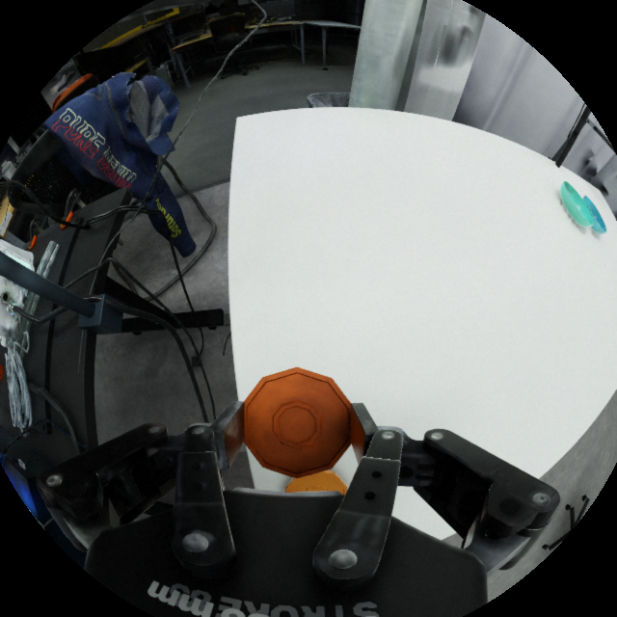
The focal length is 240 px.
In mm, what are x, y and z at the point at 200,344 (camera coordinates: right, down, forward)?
(-495, 165, 999)

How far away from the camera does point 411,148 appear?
33.3 centimetres

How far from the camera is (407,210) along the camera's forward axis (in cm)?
28.8

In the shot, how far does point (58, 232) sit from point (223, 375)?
827 mm

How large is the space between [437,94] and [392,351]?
74.7 cm

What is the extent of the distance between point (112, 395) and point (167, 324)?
1022 millimetres

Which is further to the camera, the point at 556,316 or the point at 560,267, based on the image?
the point at 560,267

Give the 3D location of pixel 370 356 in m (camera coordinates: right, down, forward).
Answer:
(0.063, 0.049, 0.233)

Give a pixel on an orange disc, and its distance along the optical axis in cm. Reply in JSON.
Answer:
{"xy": [307, 443], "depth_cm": 11.3}

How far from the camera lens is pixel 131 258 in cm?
115.6

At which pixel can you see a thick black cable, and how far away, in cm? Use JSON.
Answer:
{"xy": [113, 304], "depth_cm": 27.7}

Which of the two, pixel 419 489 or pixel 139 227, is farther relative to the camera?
pixel 139 227

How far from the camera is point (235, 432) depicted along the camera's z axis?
0.10 m

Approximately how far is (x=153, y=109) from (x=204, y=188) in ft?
2.80

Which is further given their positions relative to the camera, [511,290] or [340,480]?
[511,290]

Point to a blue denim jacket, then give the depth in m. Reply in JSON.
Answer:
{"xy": [101, 139], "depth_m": 0.340}

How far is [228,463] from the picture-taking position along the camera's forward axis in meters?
0.08

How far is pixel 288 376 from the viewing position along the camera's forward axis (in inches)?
4.92

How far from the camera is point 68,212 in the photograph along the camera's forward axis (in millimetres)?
317

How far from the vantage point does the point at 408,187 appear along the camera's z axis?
30.2cm
